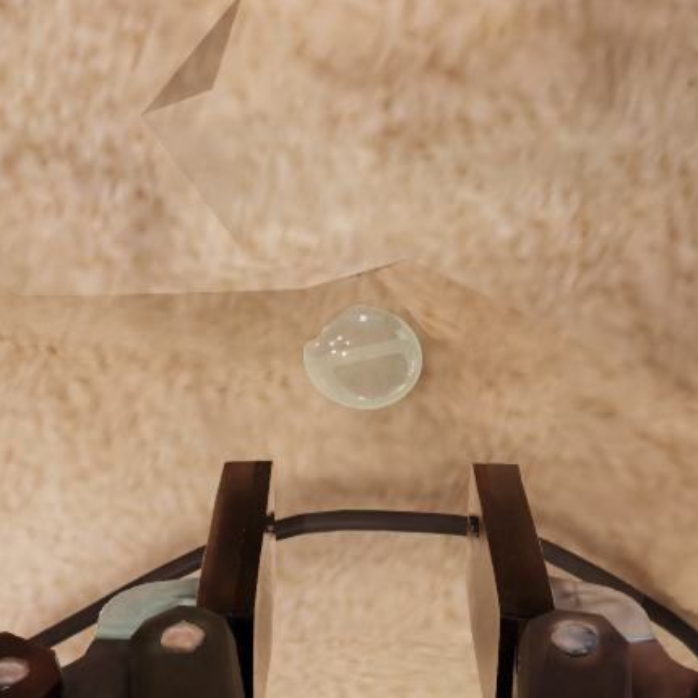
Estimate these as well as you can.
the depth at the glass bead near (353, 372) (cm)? Maybe 22.2 centimetres.
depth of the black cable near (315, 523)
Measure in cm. Close to 22.9 centimetres.
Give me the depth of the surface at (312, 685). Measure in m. 0.259 metres from the camera.
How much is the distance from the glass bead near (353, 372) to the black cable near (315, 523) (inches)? About 1.1 inches, straight-line.
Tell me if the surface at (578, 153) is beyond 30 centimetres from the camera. no
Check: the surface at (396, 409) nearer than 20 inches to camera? yes
